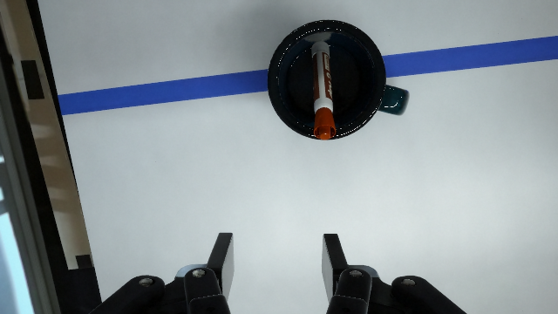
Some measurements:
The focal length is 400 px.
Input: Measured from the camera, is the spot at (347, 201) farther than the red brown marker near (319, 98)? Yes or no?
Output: Yes
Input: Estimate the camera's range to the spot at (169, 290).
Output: Around 15.0 centimetres
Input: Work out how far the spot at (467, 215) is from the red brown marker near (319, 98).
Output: Around 23.4 centimetres
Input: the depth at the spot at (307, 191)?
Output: Around 46.5 centimetres
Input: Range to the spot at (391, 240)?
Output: Around 46.8 centimetres
